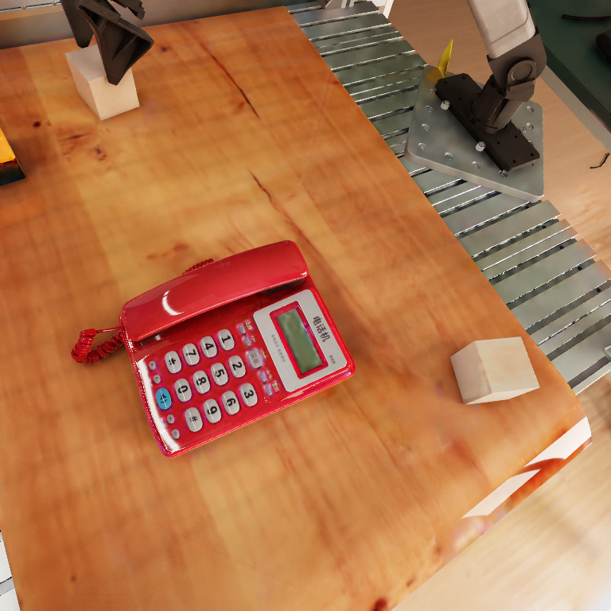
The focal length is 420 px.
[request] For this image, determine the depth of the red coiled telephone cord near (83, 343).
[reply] That's 41.1 centimeters.
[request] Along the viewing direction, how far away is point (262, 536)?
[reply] Somewhere near 39.8 centimeters.
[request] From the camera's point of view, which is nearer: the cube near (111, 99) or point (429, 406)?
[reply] point (429, 406)
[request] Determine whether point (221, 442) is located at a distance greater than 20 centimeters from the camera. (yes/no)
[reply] yes
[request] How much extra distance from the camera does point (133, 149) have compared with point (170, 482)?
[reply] 16.1 centimeters more distance.
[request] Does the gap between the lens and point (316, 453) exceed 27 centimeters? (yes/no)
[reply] yes
